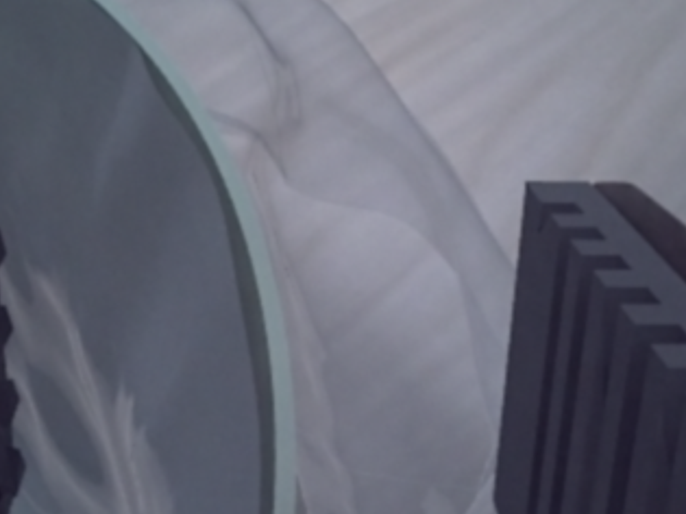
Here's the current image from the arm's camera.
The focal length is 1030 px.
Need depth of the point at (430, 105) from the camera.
approximately 264 mm

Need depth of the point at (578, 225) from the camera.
approximately 59 mm

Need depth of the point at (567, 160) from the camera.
approximately 258 mm

